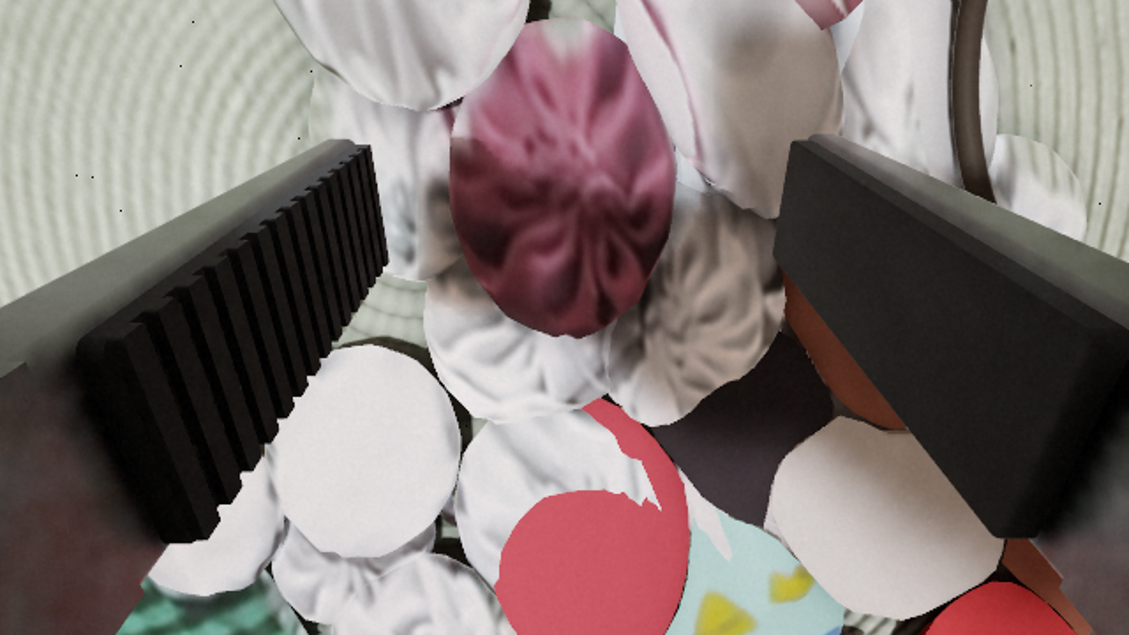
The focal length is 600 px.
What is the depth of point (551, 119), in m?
0.136
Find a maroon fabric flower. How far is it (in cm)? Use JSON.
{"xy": [584, 177], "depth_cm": 13.7}
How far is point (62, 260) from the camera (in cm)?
16.2
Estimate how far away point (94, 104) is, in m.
0.155
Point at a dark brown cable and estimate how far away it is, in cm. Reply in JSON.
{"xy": [967, 133], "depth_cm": 13.8}
